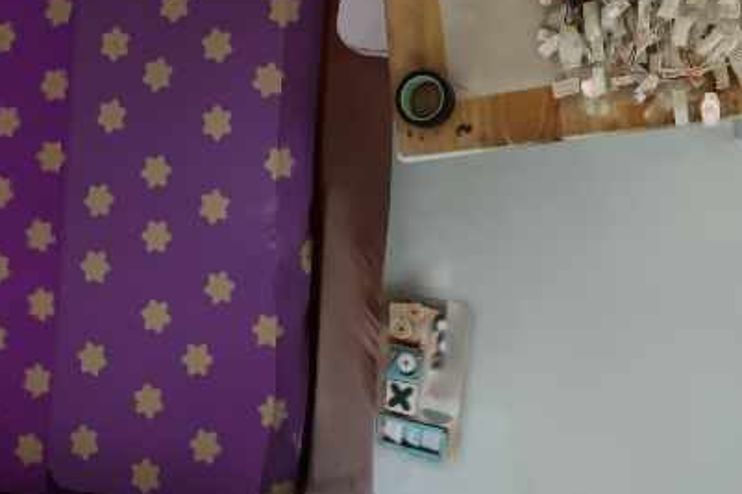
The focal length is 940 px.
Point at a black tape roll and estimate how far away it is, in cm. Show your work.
Pixel: (430, 123)
Opposite edges: (403, 77), (445, 120)
Size in pixels = √((445 − 403)² + (120 − 77)²) = 60 px
True size ≈ 5.6 cm
Depth = focal length × true size ÷ size in pixels = 940 × 5.6 ÷ 60 = 87.7 cm
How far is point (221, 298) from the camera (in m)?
1.33
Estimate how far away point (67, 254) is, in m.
1.41
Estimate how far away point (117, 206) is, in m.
1.38
